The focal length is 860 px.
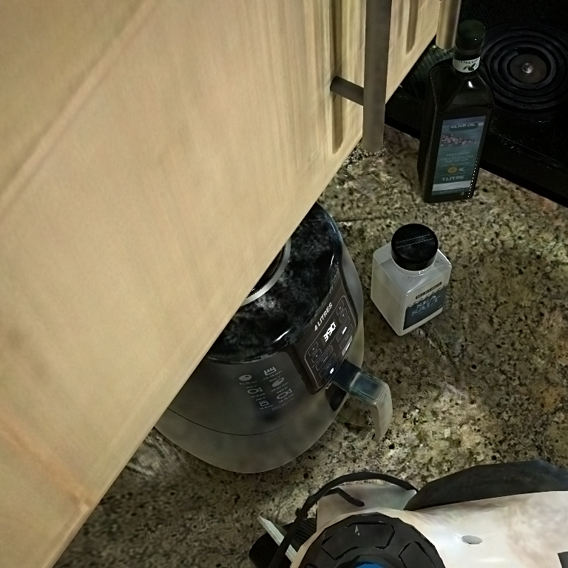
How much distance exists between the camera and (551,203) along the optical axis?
1.210m

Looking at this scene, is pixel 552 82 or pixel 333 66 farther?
pixel 552 82

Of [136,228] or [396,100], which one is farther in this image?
[396,100]

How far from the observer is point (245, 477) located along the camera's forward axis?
1.062m

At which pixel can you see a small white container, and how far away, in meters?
[421, 284], 1.023 meters

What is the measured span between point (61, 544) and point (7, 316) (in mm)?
190

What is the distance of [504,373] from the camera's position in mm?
1101

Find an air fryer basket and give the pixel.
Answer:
(381, 408)

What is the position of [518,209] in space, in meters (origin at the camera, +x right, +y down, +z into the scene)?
(0.330, -0.105, 1.208)

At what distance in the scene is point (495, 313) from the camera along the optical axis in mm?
1139

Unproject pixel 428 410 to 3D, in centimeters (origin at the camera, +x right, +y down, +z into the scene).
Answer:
(18.3, 16.0, 108.5)

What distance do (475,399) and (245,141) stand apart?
0.756 metres

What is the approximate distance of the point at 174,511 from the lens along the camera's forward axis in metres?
1.049

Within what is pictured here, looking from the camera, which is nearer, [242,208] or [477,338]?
[242,208]

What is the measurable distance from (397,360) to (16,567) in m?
0.758

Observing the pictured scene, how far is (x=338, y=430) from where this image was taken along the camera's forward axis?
42.57 inches

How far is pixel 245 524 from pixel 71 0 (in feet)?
2.838

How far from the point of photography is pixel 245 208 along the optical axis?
450 mm

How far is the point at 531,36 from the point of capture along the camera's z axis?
129.3cm

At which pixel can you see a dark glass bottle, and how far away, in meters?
[455, 174], 1.158 meters
